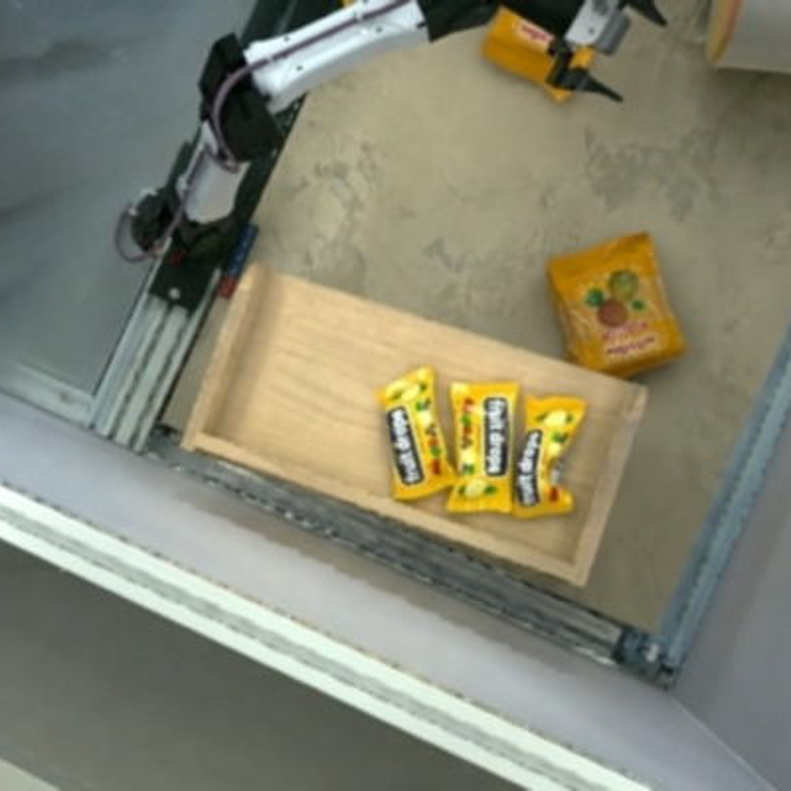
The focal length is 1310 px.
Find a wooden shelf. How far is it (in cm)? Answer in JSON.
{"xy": [297, 382], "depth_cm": 129.7}
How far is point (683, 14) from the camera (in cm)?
170.9
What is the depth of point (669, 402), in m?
1.659
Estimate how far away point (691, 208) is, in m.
1.681
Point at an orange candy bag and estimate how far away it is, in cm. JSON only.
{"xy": [596, 293], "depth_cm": 161.7}
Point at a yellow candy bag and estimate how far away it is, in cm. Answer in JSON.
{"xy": [477, 463], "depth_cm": 124.0}
